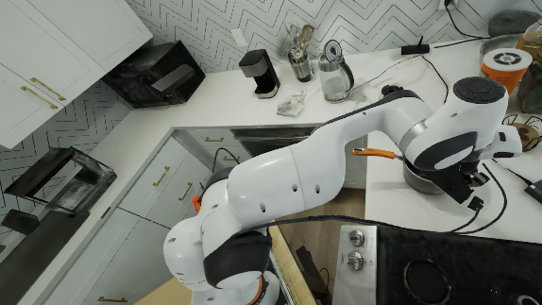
How far is the dish towel at pixel column 280, row 108 away from the power adapter at pixel column 538, row 194?
=> 43.2 inches
how far is it the green plant at pixel column 535, row 93 to the steel utensil holder at pixel column 304, row 67
=> 40.8 inches
distance camera the green plant at pixel column 535, row 93
=> 22.2 inches
